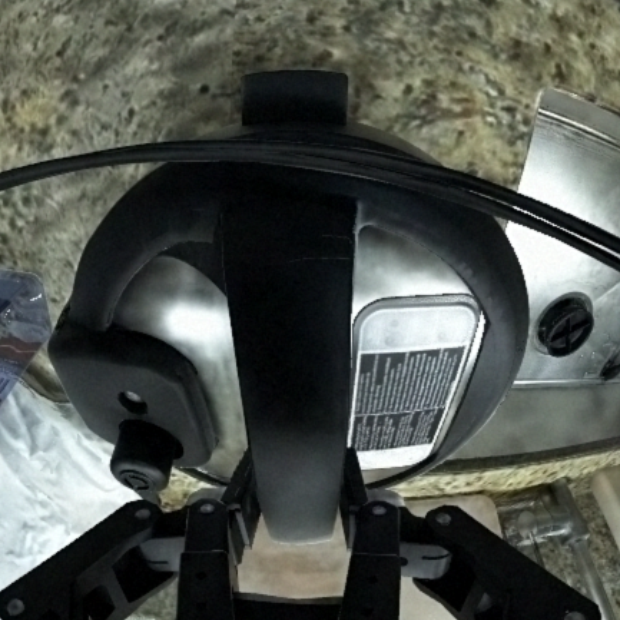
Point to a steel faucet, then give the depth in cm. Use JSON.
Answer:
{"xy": [574, 526], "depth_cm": 36.0}

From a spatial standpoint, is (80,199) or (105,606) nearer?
(105,606)

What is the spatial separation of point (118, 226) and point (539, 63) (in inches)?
9.60

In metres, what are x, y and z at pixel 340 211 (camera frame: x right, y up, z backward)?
(0.009, 0.028, -0.105)

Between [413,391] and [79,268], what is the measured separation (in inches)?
5.87

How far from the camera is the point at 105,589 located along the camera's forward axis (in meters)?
0.068

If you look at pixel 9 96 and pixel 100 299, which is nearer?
pixel 100 299

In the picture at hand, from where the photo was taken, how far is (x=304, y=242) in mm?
99

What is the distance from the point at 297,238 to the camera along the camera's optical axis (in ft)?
0.326

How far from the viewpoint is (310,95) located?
11.7 centimetres

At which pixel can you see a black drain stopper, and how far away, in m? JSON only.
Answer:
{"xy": [574, 331], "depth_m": 0.444}

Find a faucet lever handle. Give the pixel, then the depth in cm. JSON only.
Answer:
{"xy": [540, 519], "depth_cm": 36.8}

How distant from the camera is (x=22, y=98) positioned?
0.166 metres

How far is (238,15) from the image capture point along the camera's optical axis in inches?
6.15

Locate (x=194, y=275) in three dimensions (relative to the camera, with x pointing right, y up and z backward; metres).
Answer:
(-0.039, 0.012, -0.123)

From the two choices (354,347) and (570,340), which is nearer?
(354,347)

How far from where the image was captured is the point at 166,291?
4.98 inches

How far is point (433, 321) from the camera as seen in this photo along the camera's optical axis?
135mm

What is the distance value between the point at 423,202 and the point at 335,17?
133mm

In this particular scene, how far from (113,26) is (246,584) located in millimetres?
480
